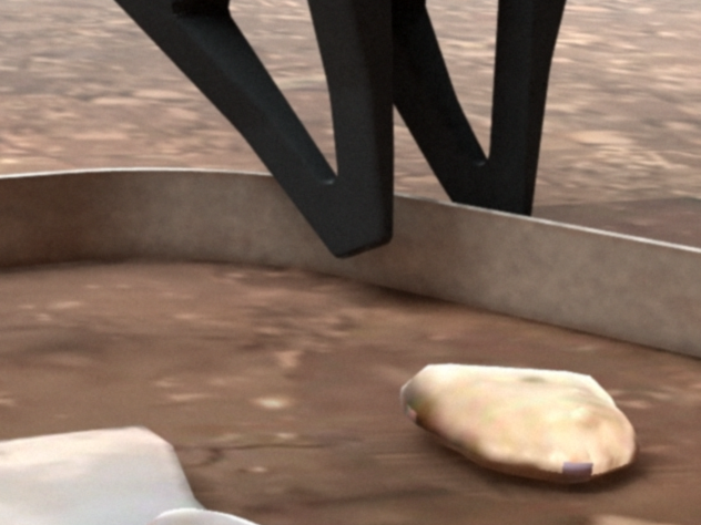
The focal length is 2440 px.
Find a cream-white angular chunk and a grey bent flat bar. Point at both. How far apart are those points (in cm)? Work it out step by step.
Cream-white angular chunk: at (549, 414), depth ≈ 37.0 cm
Grey bent flat bar: at (592, 268), depth ≈ 46.8 cm
Offset in the image plane ≈ 3.1 cm
Depth offset = 46.8 - 37.0 = 9.8 cm
Total distance = √(offset in the image plane² + depth offset²) = √(3.1² + 9.8²) = 10.3 cm
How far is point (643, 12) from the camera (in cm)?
113.1
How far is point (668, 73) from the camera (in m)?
0.896
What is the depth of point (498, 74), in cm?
51.1
